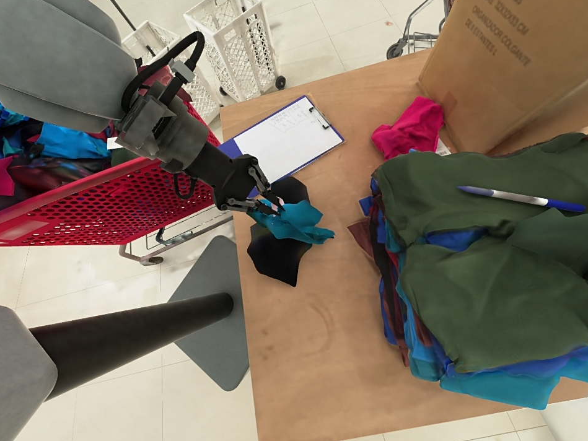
1. Now find how far the dark green garment at x=587, y=232 is from the red shopping cart at x=7, y=231. No need to be exact.
133 cm.
2. please estimate depth for the dark green garment at x=587, y=232
No need to be exact.
20 cm.
3. How far from the camera would you say the red shopping cart at x=7, y=231 is? No need to be exact.
64 cm.
4. Point x=515, y=128 from point x=212, y=344, distance? No need to be exact.
133 cm.
5. Find the depth of point x=95, y=346. No need to be exact.
40 cm.
6. Which of point x=492, y=127 and point x=212, y=344 is the camera farther from?
Point x=212, y=344.
